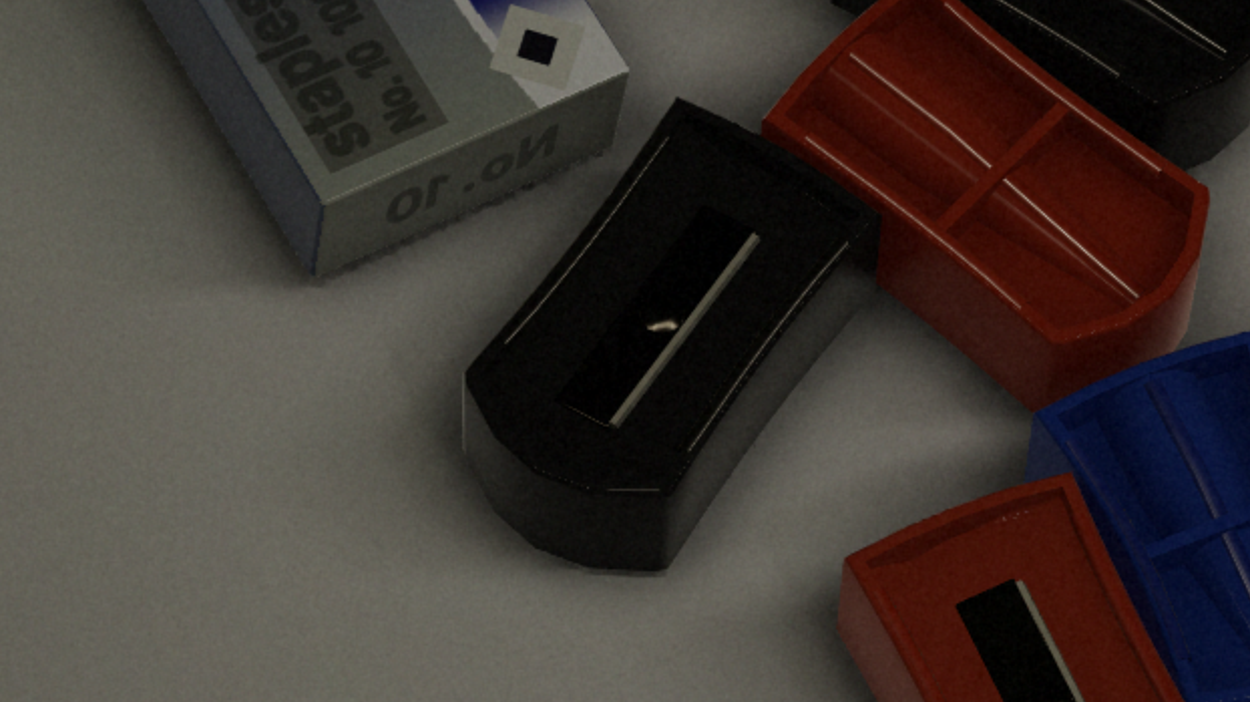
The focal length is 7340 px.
- Any idea how wide the black sharpener at column 644, row 292 is, in centimetres? Return JSON.
- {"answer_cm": 2.2}
- Tell me the distance between the camera and the black sharpener at column 644, row 292. Answer in centimetres. Return JSON.
- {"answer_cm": 59.4}
- real length of the black sharpener at column 644, row 292, in centimetres? Return JSON.
- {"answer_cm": 3.8}
